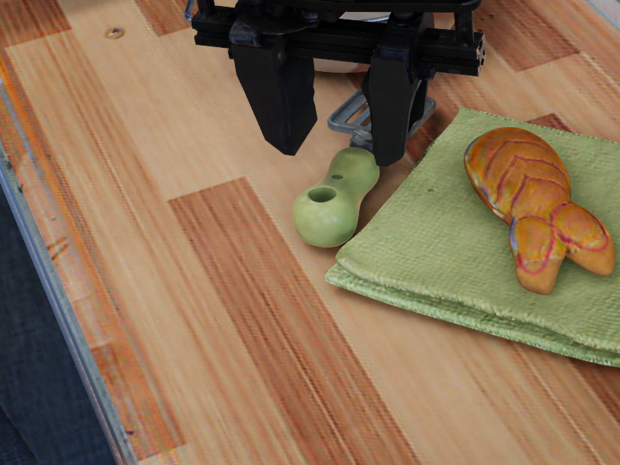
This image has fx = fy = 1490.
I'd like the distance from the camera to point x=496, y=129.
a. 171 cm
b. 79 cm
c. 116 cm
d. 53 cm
d.
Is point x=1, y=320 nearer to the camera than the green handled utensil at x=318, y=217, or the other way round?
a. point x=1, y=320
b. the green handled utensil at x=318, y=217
b.
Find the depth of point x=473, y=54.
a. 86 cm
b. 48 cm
b.
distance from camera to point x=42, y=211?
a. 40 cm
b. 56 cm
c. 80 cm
b.
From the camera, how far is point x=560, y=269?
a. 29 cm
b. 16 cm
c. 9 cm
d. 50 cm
d.
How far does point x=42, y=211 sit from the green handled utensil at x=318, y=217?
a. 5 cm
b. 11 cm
b.
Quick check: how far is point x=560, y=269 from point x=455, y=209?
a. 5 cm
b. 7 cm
a.
